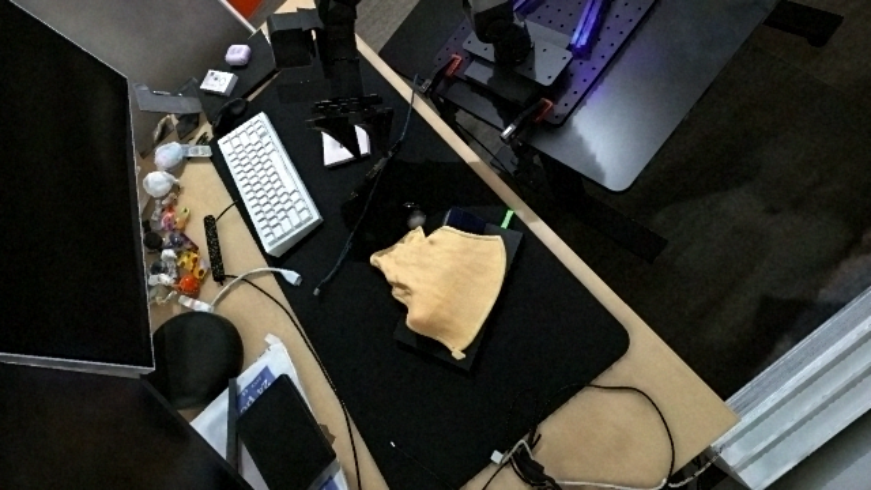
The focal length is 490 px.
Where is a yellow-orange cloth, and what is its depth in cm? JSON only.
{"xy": [455, 306], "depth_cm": 70.0}
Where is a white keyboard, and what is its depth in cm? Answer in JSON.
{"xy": [285, 213], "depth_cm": 90.5}
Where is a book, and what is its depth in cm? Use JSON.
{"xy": [470, 360], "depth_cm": 69.9}
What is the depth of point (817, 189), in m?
1.280
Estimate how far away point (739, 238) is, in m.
1.314
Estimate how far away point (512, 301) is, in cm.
72.0
